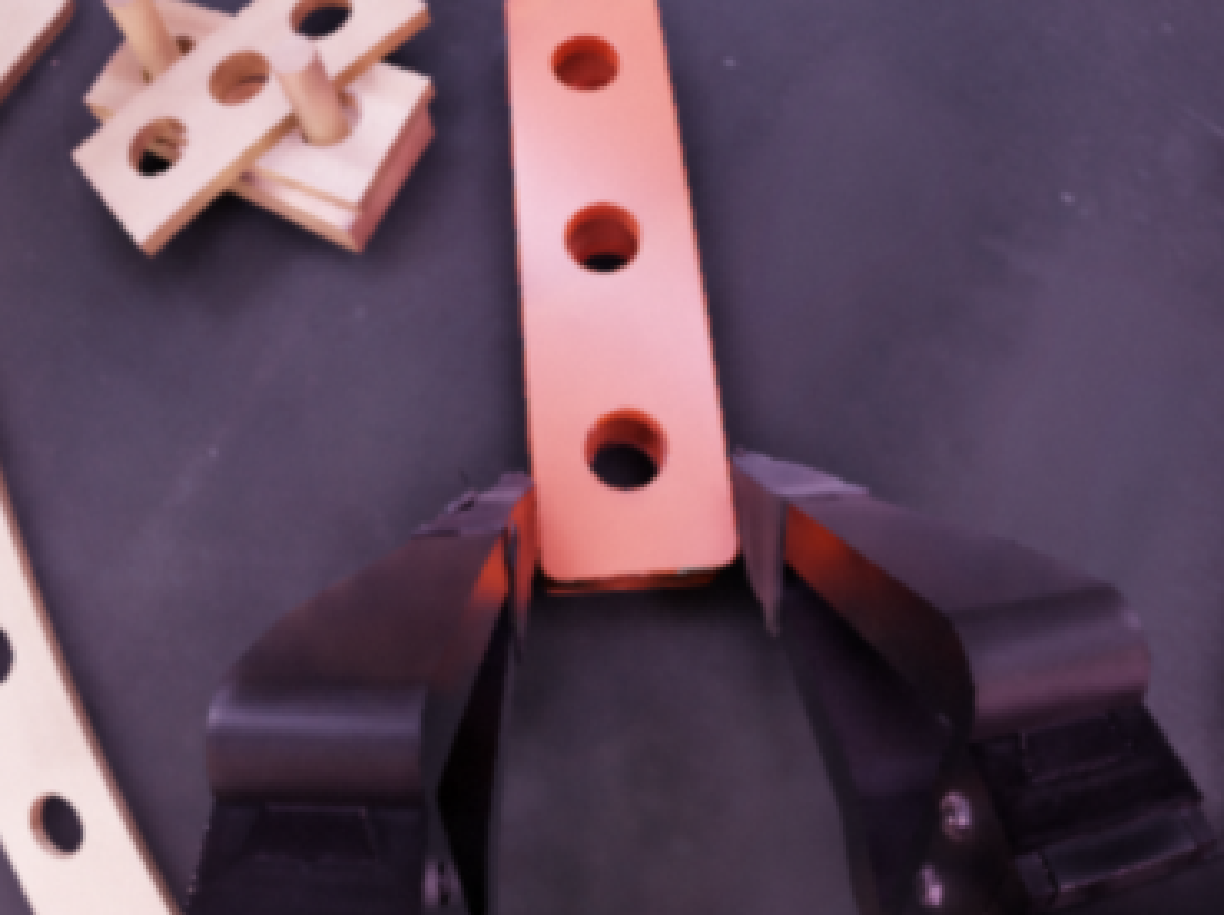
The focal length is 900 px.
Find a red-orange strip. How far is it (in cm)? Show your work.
Pixel: (615, 167)
Opposite edges: (521, 288), (699, 272)
Apparent span = √((699 - 521)² + (288 - 272)²) = 179 px
Actual span ≈ 2.9 cm
Distance = focal length · actual span / apparent span = 900 · 2.9 / 179 = 14.6 cm
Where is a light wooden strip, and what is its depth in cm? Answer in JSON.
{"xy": [104, 910], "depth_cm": 12.4}
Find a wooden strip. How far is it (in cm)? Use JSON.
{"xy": [379, 137], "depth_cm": 15.5}
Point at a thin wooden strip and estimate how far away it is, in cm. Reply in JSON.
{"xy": [213, 127], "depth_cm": 15.0}
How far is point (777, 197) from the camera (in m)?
0.171
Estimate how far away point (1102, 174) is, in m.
0.176
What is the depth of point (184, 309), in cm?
16.2
